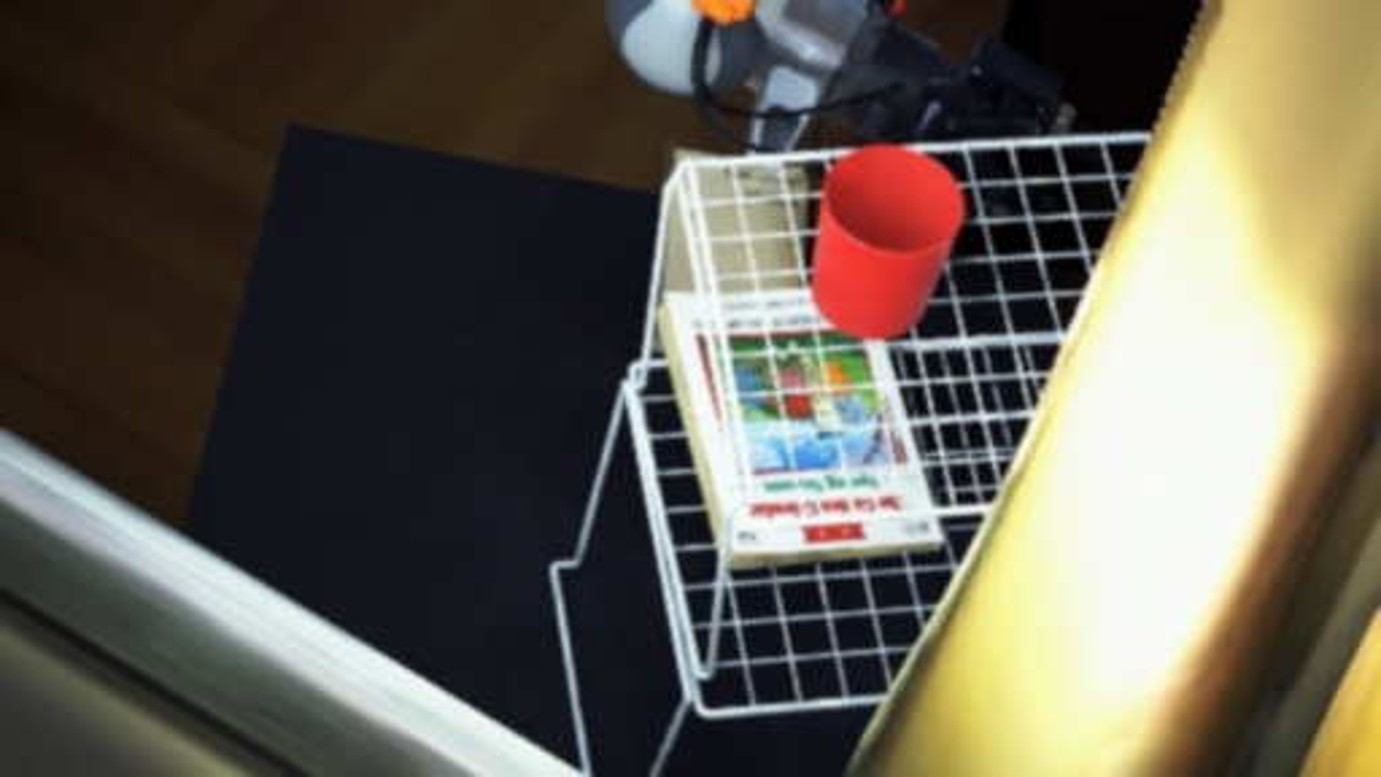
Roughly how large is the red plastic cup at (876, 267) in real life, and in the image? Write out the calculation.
Real size ≈ 10.4 cm
Opposite edges: (859, 336), (906, 148)
Size in pixels = sqrt((906 - 859)^2 + (336 - 148)^2) = 194 px
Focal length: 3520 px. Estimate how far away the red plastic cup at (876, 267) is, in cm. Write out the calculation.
Depth = focal length * real size / size in pixels = 3520 * 10.4 / 194 = 188.7 cm
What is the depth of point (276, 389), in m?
2.305
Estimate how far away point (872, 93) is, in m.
2.219
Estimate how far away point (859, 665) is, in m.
2.241
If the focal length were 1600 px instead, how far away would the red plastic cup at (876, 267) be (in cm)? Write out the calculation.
Depth = focal length * real size / size in pixels = 1600 * 10.4 / 194 = 85.8 cm
